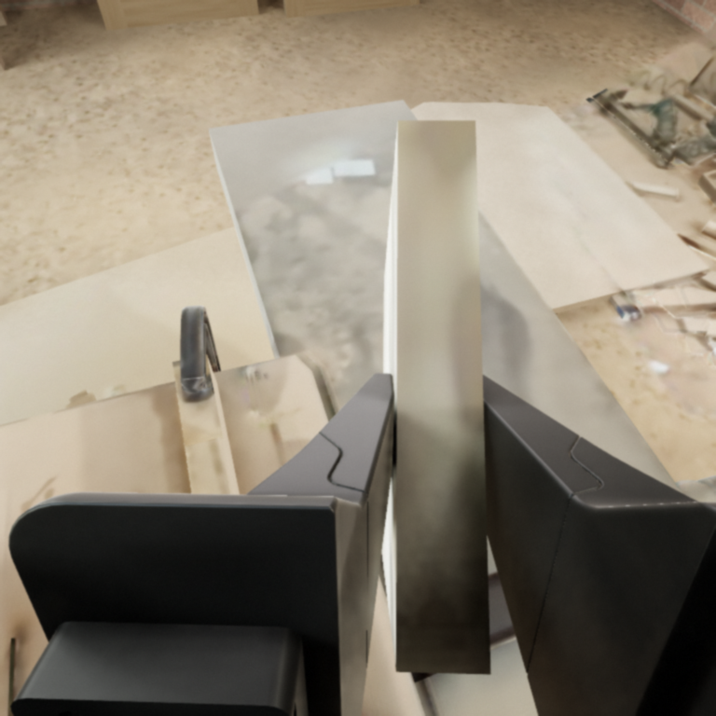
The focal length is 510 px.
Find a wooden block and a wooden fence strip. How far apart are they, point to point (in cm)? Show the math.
Wooden block: at (426, 228), depth ≈ 10.0 cm
Wooden fence strip: at (213, 451), depth ≈ 38.6 cm
Gap across the image ≈ 15.7 cm
Depth gap = 38.6 - 10.0 = 28.6 cm
Straight-line distance = √(gap across the image² + depth gap²) = √(15.7² + 28.6²) = 32.6 cm
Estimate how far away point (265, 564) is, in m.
0.044
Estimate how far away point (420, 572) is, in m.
0.089
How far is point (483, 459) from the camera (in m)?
0.092
